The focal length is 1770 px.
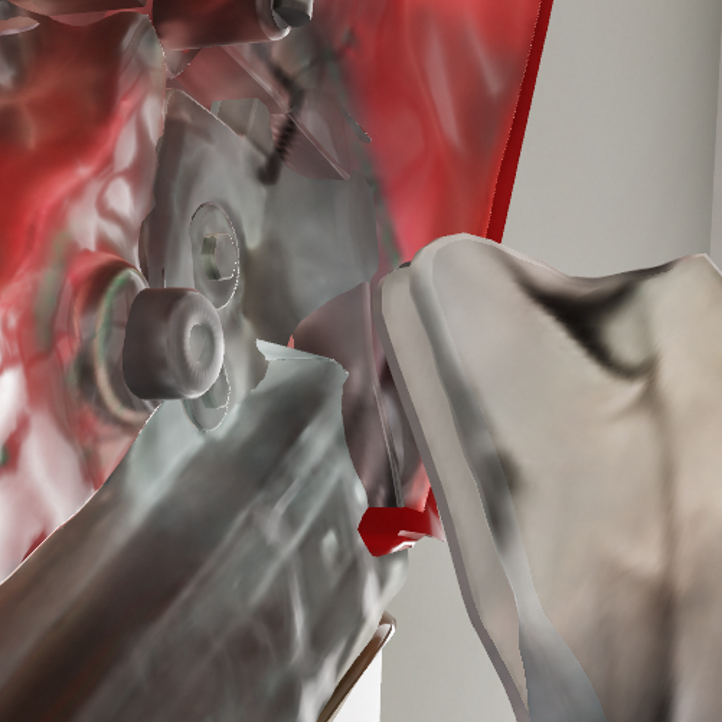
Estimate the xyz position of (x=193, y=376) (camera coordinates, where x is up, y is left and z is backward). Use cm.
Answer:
(-0.3, 3.1, -33.0)

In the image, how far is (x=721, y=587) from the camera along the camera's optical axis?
0.123 meters

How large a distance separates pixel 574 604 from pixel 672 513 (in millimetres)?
12

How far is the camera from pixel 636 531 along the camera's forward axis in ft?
0.437

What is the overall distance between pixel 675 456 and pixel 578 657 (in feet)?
0.057

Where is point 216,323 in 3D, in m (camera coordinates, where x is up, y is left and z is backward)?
(0.007, 0.027, -0.339)

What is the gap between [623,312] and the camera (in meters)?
0.146

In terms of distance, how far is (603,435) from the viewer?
137 millimetres

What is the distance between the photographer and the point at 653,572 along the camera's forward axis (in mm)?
130

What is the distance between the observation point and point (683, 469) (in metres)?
0.131

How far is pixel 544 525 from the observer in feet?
0.460

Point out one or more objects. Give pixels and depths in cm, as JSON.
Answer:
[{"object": "rubber hood stopper", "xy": [166, 343], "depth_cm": 32.5}]

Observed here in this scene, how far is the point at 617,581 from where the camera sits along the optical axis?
0.437 ft
